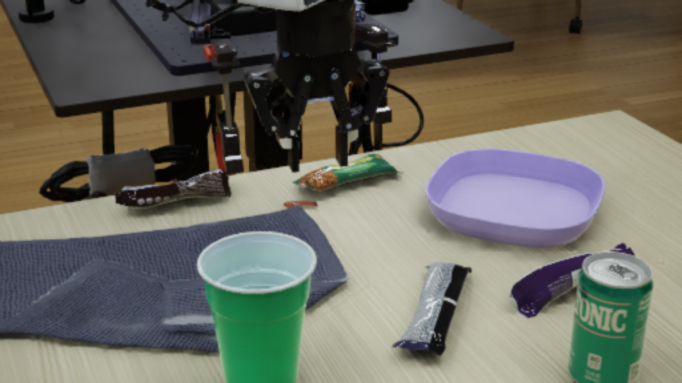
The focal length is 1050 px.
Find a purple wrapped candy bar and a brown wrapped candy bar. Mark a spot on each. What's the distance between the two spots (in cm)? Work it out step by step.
Purple wrapped candy bar: at (537, 289), depth ≈ 96.3 cm
Brown wrapped candy bar: at (212, 178), depth ≈ 115.5 cm
Offset in the image plane ≈ 33.7 cm
Depth offset = 115.5 - 96.3 = 19.2 cm
Distance = √(offset in the image plane² + depth offset²) = √(33.7² + 19.2²) = 38.8 cm
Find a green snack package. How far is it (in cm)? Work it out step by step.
Position in the image: (362, 168)
Opposite edges: (294, 183), (388, 163)
Apparent span = √((388 - 294)² + (183 - 163)²) = 96 px
Real span ≈ 11.3 cm
Distance from the camera = focal length · real span / apparent span = 1050 · 11.3 / 96 = 123.6 cm
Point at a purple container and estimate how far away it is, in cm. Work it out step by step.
Position in the image: (544, 212)
Opposite edges: (427, 183), (596, 211)
Apparent span = √((596 - 427)² + (211 - 183)²) = 171 px
Real span ≈ 18.1 cm
Distance from the camera = focal length · real span / apparent span = 1050 · 18.1 / 171 = 111.1 cm
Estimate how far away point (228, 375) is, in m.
0.835
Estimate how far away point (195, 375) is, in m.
0.875
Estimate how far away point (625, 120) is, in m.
1.383
